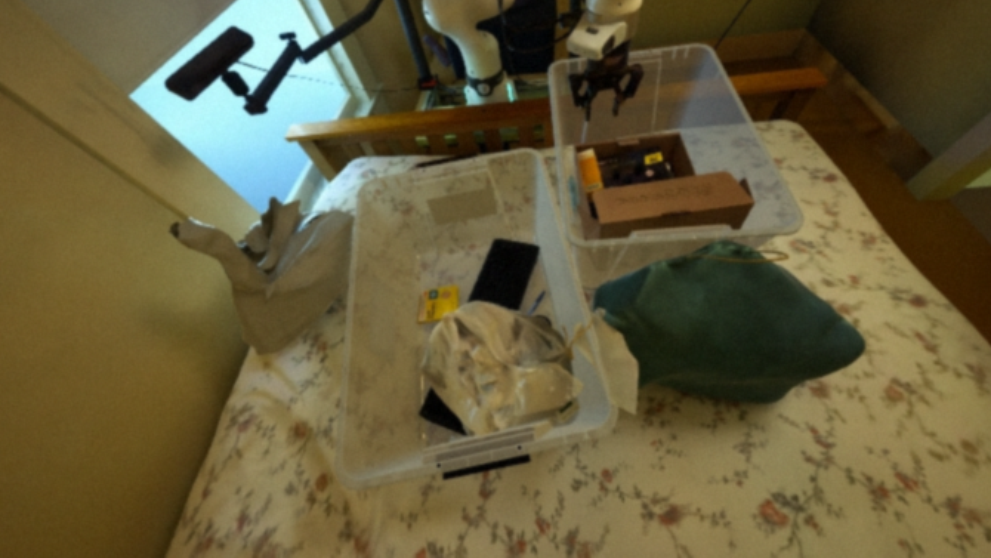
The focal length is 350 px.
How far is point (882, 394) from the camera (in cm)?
61.1
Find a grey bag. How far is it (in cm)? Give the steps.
Location: (309, 274)
Edges: (232, 283), (339, 210)
Span in the image = sqrt((339 - 232)^2 + (283 - 210)^2) = 130 px
Actual span ≈ 26.0 cm
Depth = focal length * actual span / span in the image = 350 * 26.0 / 130 = 70.0 cm
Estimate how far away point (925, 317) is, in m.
0.682
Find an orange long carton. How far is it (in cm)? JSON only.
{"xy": [586, 165], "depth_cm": 90.1}
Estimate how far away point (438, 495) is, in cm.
62.9
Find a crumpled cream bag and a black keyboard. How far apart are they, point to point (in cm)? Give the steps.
Crumpled cream bag: pixel (491, 345), depth ≈ 63.9 cm
Black keyboard: pixel (505, 265), depth ≈ 87.2 cm
Gap in the image plane ≈ 12.9 cm
Depth gap = 87.2 - 63.9 = 23.3 cm
Straight-line distance = sqrt(gap in the image plane^2 + depth gap^2) = sqrt(12.9^2 + 23.3^2) = 26.6 cm
